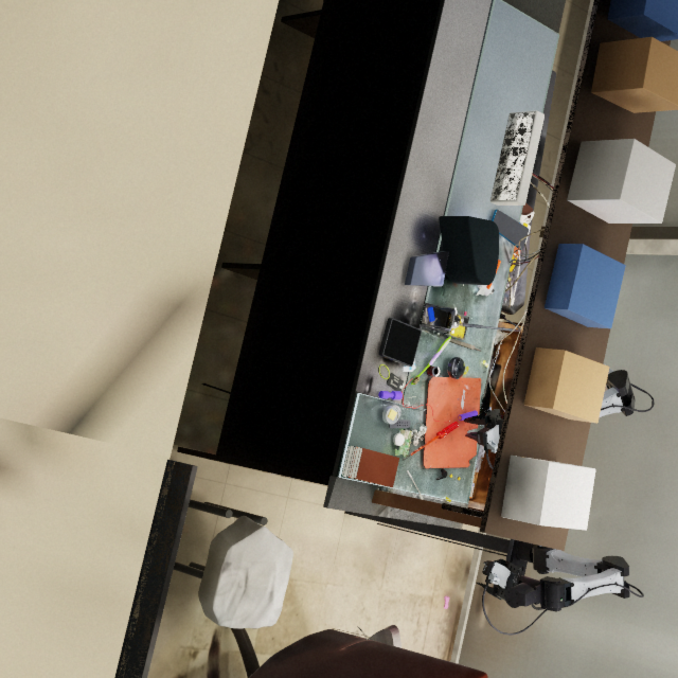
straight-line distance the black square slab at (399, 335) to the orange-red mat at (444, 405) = 0.28 meters
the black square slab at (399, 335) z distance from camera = 4.05 meters
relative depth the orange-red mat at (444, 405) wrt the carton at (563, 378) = 0.69 meters
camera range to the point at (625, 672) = 4.83 meters
